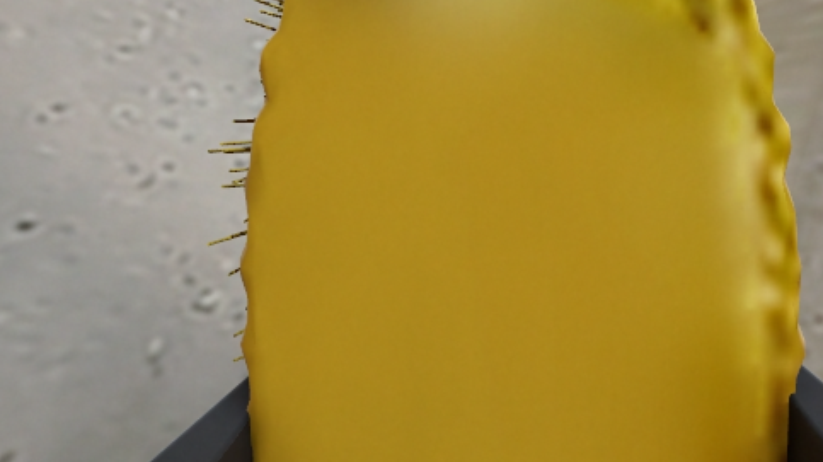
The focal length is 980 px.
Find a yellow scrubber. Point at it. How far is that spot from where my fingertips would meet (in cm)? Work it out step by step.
Where the fingertips would meet: at (516, 395), depth ≈ 11.7 cm
Yellow scrubber: at (430, 259), depth ≈ 9.7 cm
Forward = object depth − fingertip depth = 9.7 − 11.7 = -2.0 cm
Right of the fingertips ≈ -0.9 cm
Down from the fingertips ≈ -1.8 cm
Straight-line distance = √(forward² + right² + down²) = √((-2.0)² + (-0.9)² + (-1.8)²) = 2.8 cm
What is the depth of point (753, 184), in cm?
9.5
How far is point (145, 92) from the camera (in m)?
0.289
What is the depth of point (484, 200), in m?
0.096
